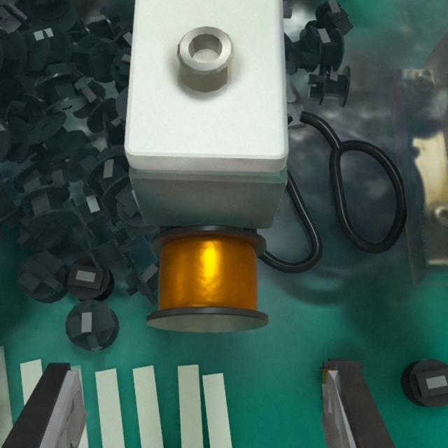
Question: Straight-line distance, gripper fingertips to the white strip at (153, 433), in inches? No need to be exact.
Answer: 9 inches.

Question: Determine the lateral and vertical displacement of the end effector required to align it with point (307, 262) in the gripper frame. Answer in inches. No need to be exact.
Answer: Right: 2 inches; down: 4 inches.

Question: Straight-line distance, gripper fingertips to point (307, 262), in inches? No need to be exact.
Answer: 10 inches.

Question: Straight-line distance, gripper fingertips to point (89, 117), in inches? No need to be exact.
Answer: 12 inches.

